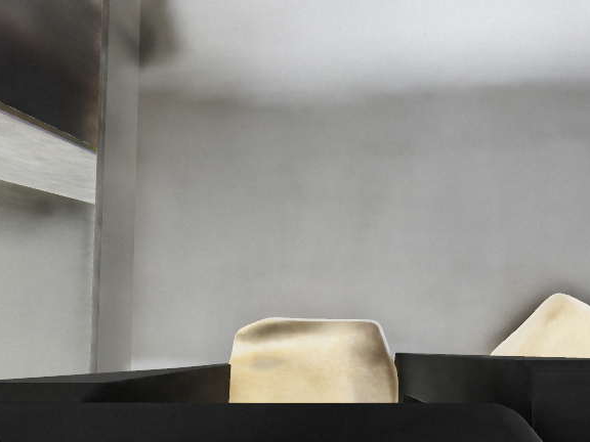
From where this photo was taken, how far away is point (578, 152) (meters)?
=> 0.161 meters.
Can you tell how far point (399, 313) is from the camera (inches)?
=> 6.5 inches.
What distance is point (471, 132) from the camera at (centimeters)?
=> 16.8 centimeters.
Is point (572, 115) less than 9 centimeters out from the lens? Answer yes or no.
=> No.
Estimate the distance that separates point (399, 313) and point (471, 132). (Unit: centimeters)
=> 7.5 centimeters.
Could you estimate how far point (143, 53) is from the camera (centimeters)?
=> 19.4 centimeters.
